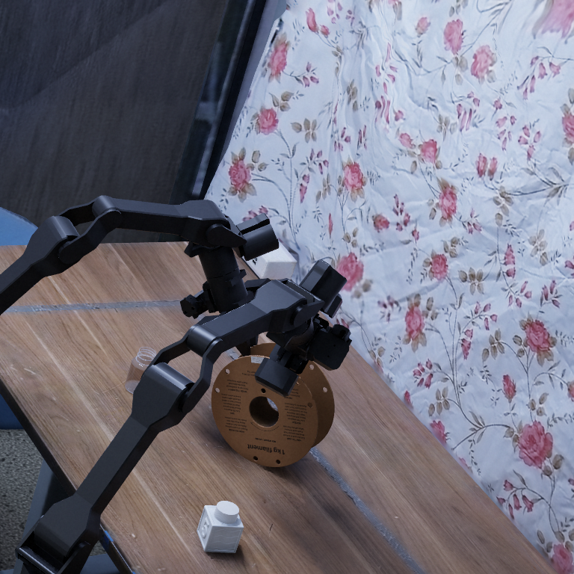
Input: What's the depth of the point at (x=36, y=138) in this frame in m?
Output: 5.32m
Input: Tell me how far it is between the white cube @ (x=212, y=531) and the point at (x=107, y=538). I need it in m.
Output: 0.16m
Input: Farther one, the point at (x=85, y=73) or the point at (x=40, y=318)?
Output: the point at (x=85, y=73)
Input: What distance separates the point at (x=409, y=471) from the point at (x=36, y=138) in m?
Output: 1.98m
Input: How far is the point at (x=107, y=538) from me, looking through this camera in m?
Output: 3.27m
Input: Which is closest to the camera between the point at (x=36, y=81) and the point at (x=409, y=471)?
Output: the point at (x=409, y=471)
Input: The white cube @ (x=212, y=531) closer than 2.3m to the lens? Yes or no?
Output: no
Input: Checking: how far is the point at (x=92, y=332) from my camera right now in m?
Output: 3.78m
